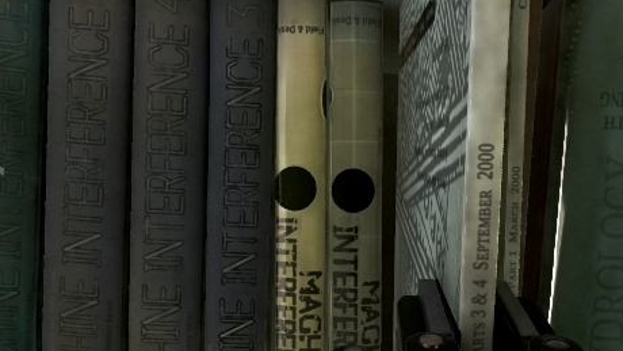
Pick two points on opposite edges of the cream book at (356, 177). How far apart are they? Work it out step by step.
Actual size ≈ 2.8 cm
Edge pixels: (329, 177), (381, 178)
Apparent size = √((381 - 329)² + (178 - 177)²) = 52 px
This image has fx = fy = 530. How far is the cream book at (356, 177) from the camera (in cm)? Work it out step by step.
Depth = focal length · actual size / apparent size = 530 · 2.8 / 52 = 28.5 cm
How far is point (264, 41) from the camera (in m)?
0.275
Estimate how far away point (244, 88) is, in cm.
27.7
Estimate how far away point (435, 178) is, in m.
0.165
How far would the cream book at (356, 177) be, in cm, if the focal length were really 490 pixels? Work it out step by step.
Depth = focal length · actual size / apparent size = 490 · 2.8 / 52 = 26.4 cm
